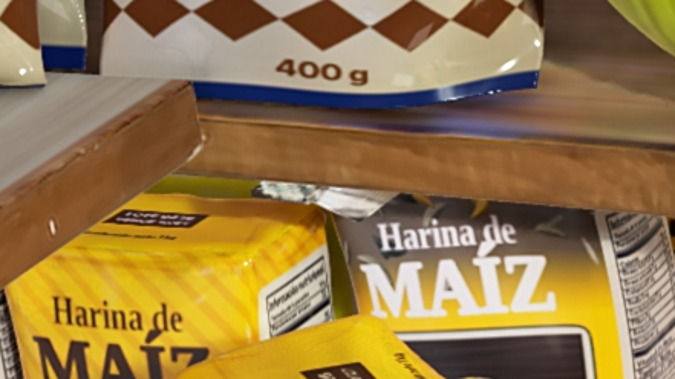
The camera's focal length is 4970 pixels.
- What depth would a depth sensor at the camera report for point (256, 286)? Answer in cm. Answer in JSON.
- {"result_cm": 174}
- Where along the depth axis is point (669, 285), counting from the camera? Answer in cm. Answer in JSON.
- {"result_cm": 178}
- Estimate the camera's range to point (305, 188). Answer in cm. Answer in JSON.
- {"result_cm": 168}
- How far would I have to move to get from point (518, 46) to point (669, 285) in a straight line? Answer in cm. Answer in JSON.
- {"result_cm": 15}
- What's the spatial distance between point (443, 182) and point (256, 286)? Answer in cm. Answer in JSON.
- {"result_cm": 11}
